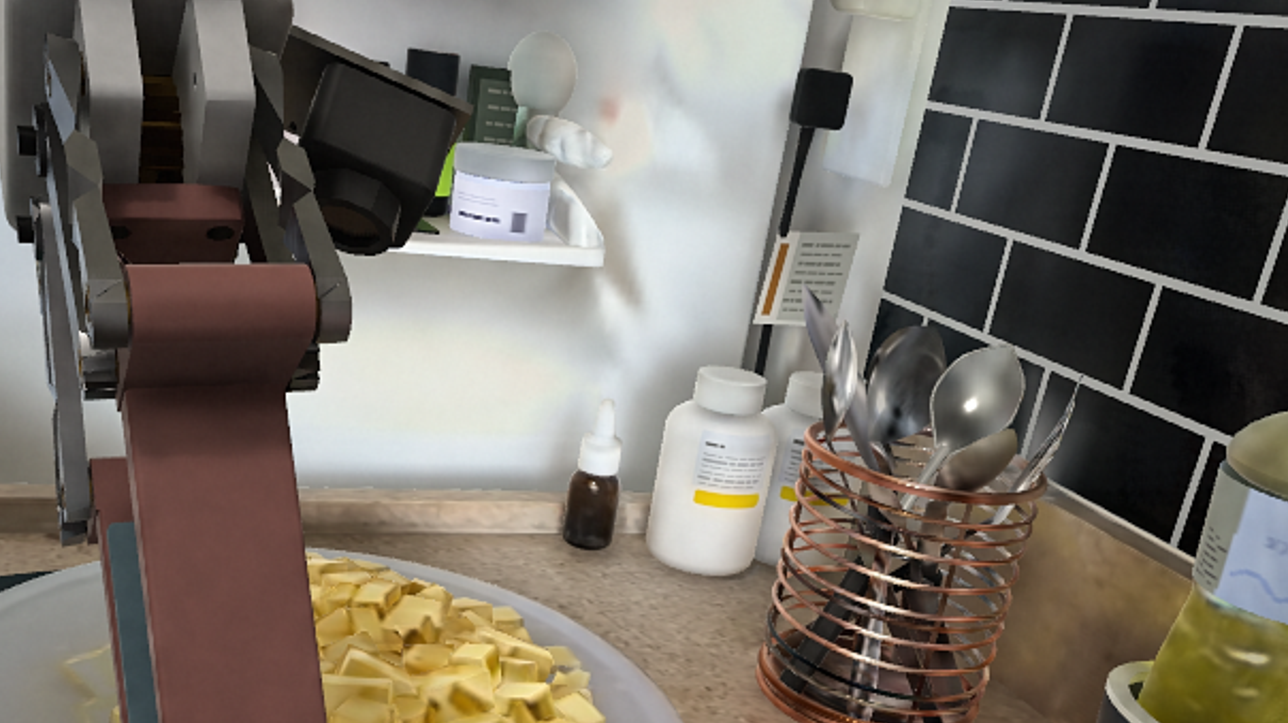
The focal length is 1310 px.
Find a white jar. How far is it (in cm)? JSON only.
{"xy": [508, 222], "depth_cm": 70.7}
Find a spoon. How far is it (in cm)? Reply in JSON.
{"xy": [845, 378], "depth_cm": 61.3}
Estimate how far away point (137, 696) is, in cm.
21.6
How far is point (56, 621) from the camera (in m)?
0.580
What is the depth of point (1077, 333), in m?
0.668
